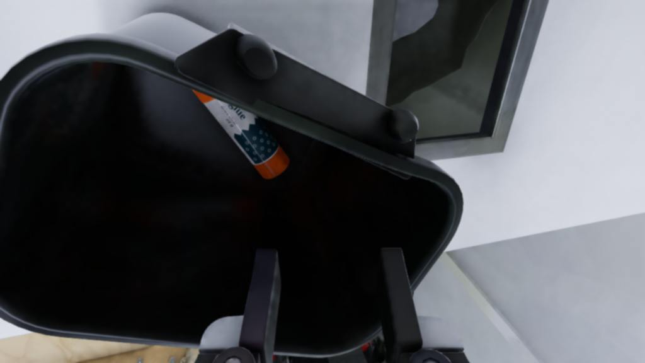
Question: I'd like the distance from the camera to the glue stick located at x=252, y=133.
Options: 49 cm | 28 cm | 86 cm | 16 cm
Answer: 28 cm

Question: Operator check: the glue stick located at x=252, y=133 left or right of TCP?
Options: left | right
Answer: left

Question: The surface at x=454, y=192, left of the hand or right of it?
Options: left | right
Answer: right

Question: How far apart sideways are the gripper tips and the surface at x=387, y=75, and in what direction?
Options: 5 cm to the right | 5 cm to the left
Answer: 5 cm to the right

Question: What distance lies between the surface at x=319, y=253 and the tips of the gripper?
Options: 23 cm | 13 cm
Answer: 13 cm

